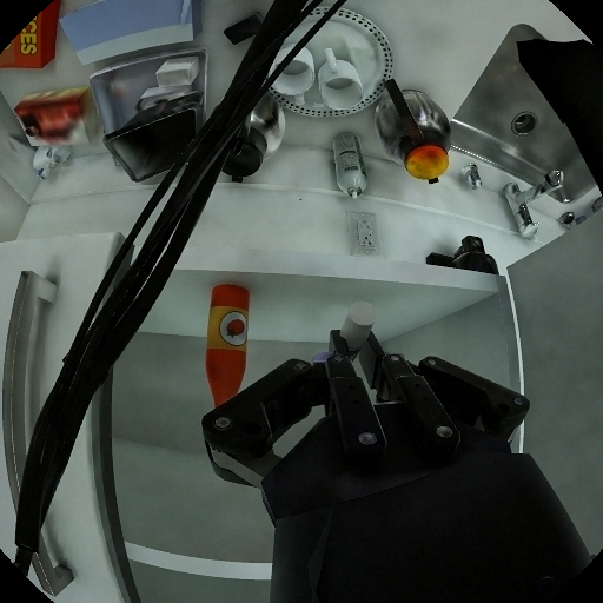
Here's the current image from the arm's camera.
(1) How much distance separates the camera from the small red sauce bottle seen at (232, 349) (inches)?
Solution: 7.4 in
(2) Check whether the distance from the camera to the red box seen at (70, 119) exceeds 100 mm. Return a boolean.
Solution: true
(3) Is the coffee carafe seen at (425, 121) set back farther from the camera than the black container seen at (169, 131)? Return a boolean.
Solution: false
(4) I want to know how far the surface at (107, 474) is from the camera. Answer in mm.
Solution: 118 mm
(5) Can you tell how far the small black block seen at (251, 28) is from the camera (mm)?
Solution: 275 mm
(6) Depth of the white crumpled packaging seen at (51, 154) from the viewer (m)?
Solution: 0.435 m
